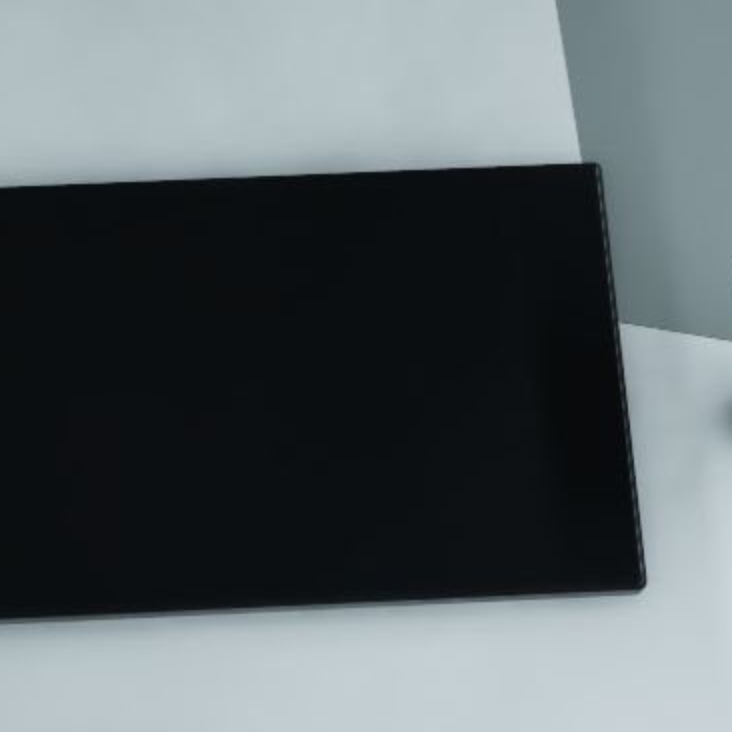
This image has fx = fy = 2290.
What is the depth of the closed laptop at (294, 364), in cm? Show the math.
Real size ≈ 25.9 cm
Edges: (286, 176), (306, 609)
Size in the image = √((306 - 286)² + (609 - 176)²) = 433 px
Distance = focal length · real size / size in the image = 2290 · 25.9 / 433 = 137.0 cm
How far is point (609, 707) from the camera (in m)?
1.272
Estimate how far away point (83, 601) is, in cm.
126.8
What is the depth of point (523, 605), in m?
1.293
